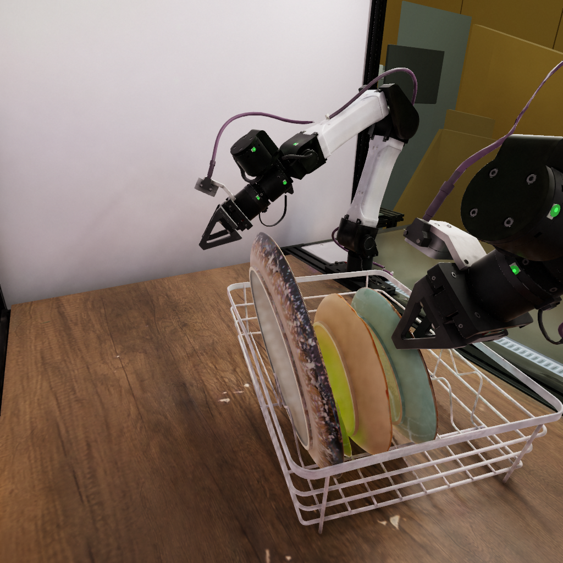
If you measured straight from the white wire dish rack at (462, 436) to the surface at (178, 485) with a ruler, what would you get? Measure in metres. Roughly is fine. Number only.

0.31

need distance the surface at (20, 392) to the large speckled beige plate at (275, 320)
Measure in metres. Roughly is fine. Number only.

0.46

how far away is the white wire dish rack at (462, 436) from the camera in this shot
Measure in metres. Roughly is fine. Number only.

0.38

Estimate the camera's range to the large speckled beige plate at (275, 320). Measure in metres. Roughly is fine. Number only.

0.38

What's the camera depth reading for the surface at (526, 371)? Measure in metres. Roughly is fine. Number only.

0.66

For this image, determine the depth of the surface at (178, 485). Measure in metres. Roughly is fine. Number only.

0.45

